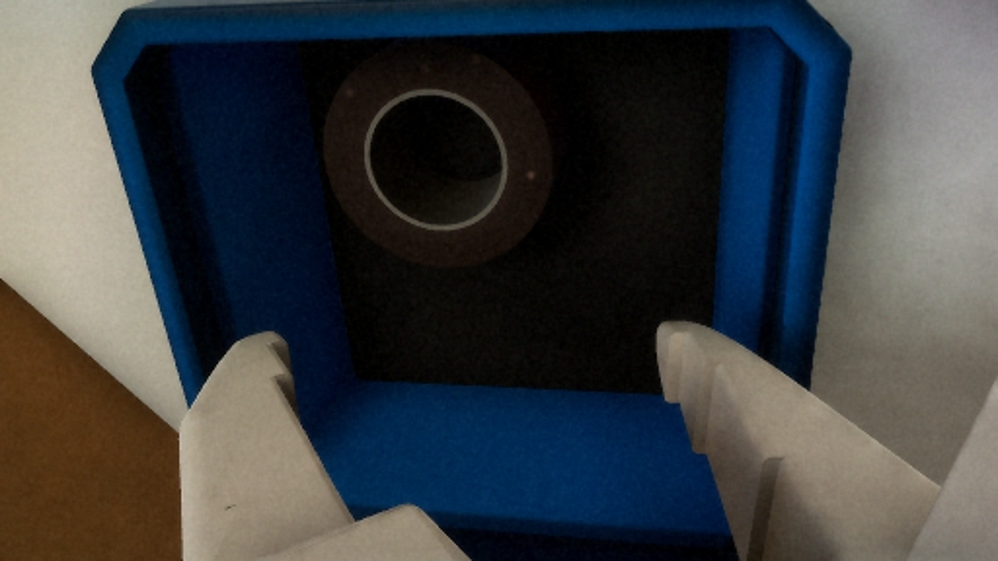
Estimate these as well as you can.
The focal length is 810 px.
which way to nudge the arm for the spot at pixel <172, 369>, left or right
Left.
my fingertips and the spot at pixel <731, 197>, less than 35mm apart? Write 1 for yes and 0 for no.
0
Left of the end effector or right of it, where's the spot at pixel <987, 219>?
Right.
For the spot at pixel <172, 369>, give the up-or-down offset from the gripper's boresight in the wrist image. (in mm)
Down by 62mm.
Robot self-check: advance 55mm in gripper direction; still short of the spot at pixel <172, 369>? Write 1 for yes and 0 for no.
1
